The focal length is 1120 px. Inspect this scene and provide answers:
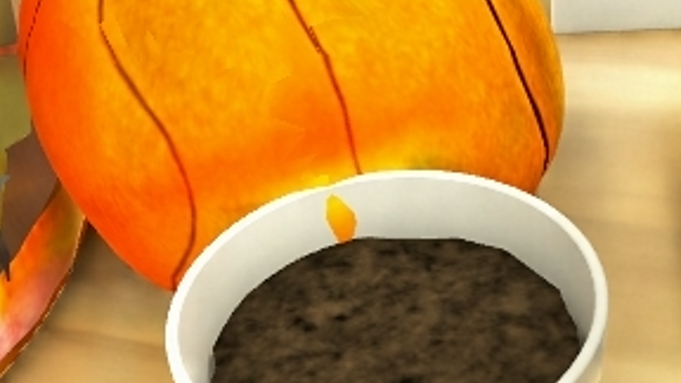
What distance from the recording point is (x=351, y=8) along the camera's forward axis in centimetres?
24.2

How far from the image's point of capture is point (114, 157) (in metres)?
0.25

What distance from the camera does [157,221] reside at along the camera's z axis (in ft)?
0.84

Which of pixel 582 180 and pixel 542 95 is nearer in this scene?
pixel 542 95

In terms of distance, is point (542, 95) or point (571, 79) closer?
point (542, 95)

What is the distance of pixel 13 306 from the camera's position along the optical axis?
0.29 meters

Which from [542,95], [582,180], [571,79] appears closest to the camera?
[542,95]

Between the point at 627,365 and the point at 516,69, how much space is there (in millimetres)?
74

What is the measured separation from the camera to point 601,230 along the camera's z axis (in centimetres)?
30.7

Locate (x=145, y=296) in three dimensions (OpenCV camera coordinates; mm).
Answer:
(-54, 29, 310)

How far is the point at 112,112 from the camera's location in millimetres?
249

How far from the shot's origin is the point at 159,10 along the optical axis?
0.798 ft

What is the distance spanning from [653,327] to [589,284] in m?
0.07

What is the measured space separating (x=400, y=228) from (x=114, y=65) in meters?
0.07

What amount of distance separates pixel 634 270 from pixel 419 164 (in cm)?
7.7

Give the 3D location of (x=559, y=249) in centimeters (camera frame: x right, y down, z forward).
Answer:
(4.3, 1.2, 22.6)

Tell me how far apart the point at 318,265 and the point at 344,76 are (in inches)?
1.63

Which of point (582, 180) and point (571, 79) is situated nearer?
point (582, 180)

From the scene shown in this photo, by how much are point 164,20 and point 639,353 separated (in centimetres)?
13.4

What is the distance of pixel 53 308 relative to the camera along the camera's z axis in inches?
12.28

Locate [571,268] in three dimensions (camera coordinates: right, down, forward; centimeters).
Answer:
(4.5, 1.5, 22.3)

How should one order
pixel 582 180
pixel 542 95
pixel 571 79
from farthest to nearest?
pixel 571 79
pixel 582 180
pixel 542 95

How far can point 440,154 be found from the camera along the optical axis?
0.25 metres
